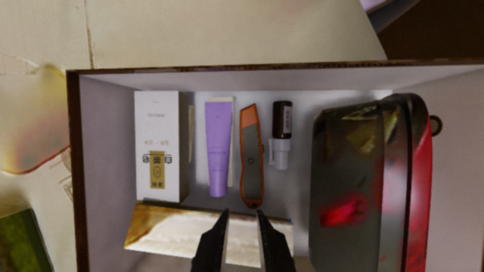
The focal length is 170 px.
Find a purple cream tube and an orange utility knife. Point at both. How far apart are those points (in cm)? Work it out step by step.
Purple cream tube: at (218, 150), depth: about 21.2 cm
Orange utility knife: at (252, 177), depth: about 23.3 cm
Difference in the image plane: about 5.9 cm
Depth difference = 23.3 - 21.2 = 2.1 cm
Distance = sqrt(difference in the image plane^2 + depth difference^2) = sqrt(5.9^2 + 2.1^2) = 6.3 cm
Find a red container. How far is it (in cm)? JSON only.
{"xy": [367, 168], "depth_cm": 14.3}
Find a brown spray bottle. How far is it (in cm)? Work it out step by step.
Pixel: (281, 110)
Edge pixels: (272, 132), (291, 134)
Size in the image = sqrt((291 - 272)^2 + (134 - 132)^2) = 19 px
Physical size: about 2.5 cm
Depth = focal length * physical size / size in the image = 170 * 2.5 / 19 = 22.4 cm
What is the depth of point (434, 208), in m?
0.165
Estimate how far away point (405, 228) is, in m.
0.128
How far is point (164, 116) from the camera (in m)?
0.203
